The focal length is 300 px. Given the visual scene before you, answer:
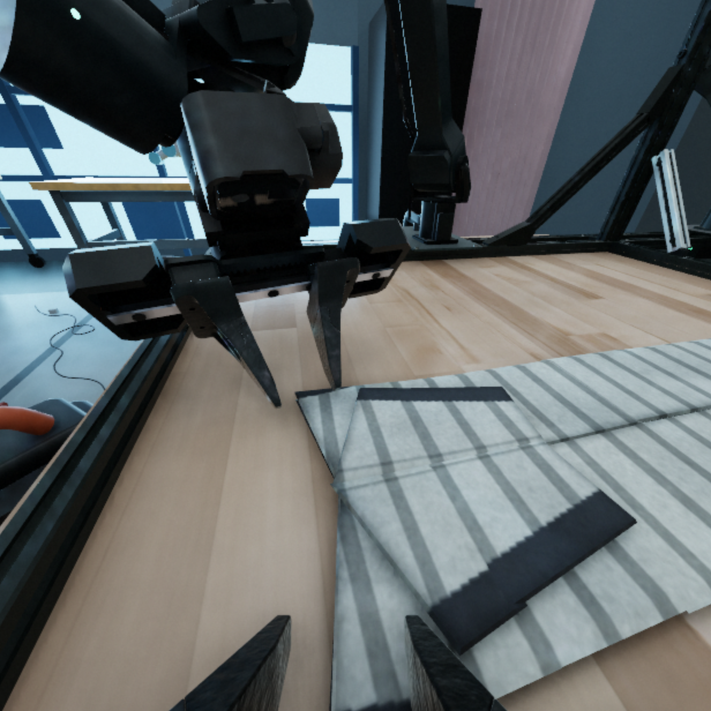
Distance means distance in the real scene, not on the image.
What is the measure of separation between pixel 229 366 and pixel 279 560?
16.6 cm

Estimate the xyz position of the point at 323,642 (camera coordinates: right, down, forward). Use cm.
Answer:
(-1.1, 10.2, 9.4)

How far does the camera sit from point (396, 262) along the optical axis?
221mm

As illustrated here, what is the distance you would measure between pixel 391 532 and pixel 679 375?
26.0cm

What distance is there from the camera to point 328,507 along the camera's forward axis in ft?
0.453

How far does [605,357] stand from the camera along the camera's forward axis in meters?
0.242

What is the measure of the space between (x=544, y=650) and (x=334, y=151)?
0.217m

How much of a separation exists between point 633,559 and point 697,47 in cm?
74.3

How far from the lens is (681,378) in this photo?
8.53 inches

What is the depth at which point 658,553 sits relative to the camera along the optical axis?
0.359 feet

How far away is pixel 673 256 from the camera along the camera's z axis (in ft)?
1.645

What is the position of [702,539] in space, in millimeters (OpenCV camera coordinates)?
(147, 79, 114)

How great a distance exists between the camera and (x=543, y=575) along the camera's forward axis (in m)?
0.100

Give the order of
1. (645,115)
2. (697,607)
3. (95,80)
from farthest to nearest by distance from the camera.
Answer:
(645,115) → (95,80) → (697,607)

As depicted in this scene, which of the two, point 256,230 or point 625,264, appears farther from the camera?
point 625,264

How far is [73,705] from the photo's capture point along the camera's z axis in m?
0.082

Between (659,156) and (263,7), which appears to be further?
(659,156)

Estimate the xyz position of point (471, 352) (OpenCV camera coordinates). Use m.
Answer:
(0.104, 0.001, 0.267)

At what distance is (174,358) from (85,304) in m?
0.103

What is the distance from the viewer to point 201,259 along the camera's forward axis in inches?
6.62

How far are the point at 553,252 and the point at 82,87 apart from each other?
0.665m

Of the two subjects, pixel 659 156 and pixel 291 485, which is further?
pixel 659 156

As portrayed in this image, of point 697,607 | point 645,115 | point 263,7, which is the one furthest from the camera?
point 645,115
